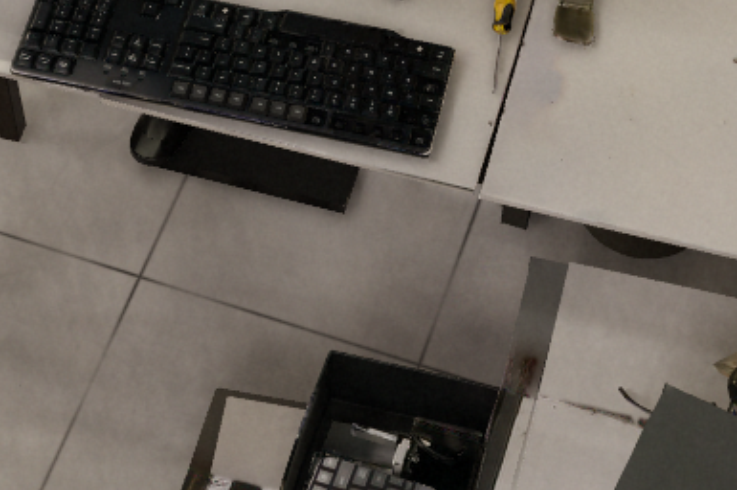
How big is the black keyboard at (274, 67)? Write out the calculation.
Physical span ≈ 43.5 cm
Opposite edges: (28, 18), (443, 101)
Span in the image = √((443 − 28)² + (101 − 18)²) = 423 px
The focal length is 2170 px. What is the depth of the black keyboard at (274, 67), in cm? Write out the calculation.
Depth = focal length × physical span ÷ span in the image = 2170 × 43.5 ÷ 423 = 223.2 cm
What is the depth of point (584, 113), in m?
2.218
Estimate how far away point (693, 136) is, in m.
2.209
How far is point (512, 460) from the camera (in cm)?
219.1
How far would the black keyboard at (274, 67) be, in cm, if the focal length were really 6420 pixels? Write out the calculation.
Depth = focal length × physical span ÷ span in the image = 6420 × 43.5 ÷ 423 = 660.2 cm
